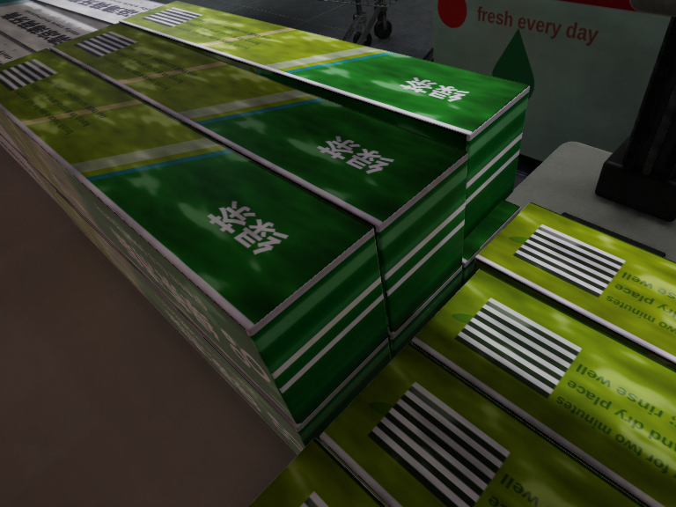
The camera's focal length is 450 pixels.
<question>What's the range from the camera to the point at (294, 465)? Reply in plain English.</question>
<answer>I'd estimate 117 mm.</answer>
<question>What is the depth value of the toothpaste box at pixel (372, 155)? Reply in plain English.</question>
<answer>The camera is 129 mm from the toothpaste box at pixel (372, 155).</answer>
<question>Find the difference in distance from the camera, the metal shopping cart at pixel (378, 13) versus the point at (239, 325). Reply in plain English.</question>
<answer>1919 mm.</answer>
<question>Measure the straight-line distance from the point at (293, 290) to the metal shopping cart at pixel (378, 13). Reply in plain English.</question>
<answer>Estimated: 2211 mm.</answer>
<question>I want to know how far the point at (112, 142) is from the toothpaste box at pixel (372, 155). Reply in plain English.</question>
<answer>Best guess: 90 mm.</answer>
<question>distance the point at (294, 465) and the point at (239, 325)
Reply in plain English.</question>
<answer>approx 46 mm</answer>
<question>Estimate the real-world distance between the point at (345, 450) and the point at (595, 487). Reply in plain English.</question>
<answer>I get 60 mm.</answer>
